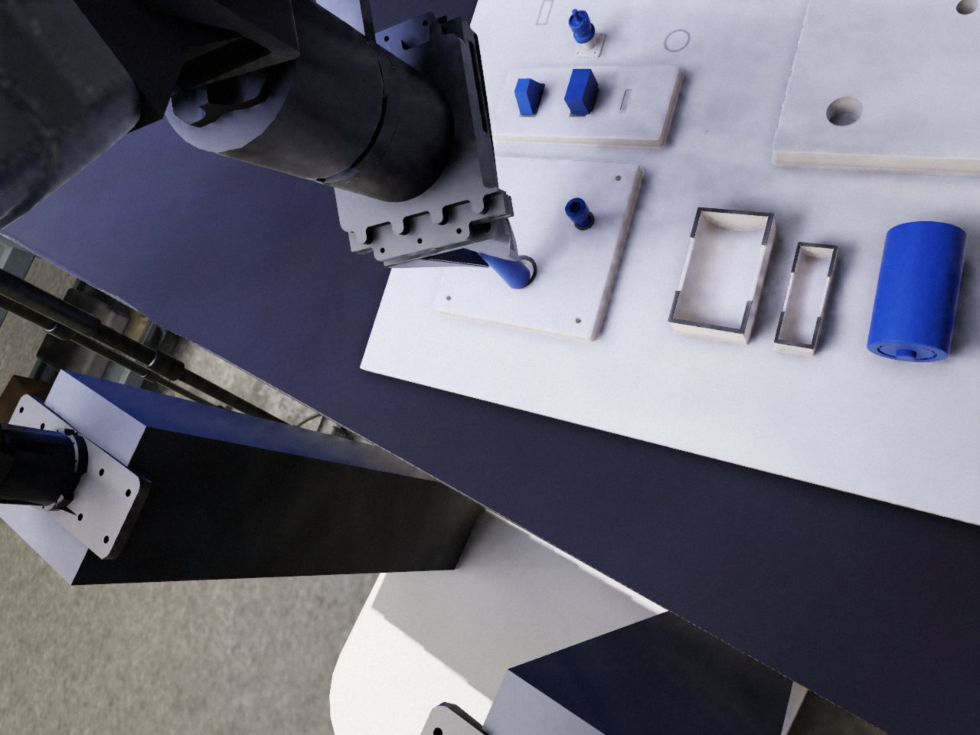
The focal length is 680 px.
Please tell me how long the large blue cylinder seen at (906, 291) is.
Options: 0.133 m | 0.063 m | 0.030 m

0.063 m

